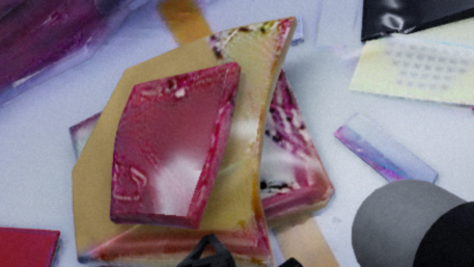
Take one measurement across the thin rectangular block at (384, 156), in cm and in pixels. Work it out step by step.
Physical span ≈ 4.6 cm
Edges: (374, 170), (397, 141)
Apparent span = √((397 − 374)² + (170 − 141)²) = 37 px
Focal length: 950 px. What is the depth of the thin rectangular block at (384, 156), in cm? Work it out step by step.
Depth = focal length × physical span ÷ apparent span = 950 × 4.6 ÷ 37 = 118.1 cm
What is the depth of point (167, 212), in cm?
115.3
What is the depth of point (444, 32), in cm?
121.8
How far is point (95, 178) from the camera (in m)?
1.27
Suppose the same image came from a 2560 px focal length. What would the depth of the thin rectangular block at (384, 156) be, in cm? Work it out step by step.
Depth = focal length × physical span ÷ apparent span = 2560 × 4.6 ÷ 37 = 318.3 cm
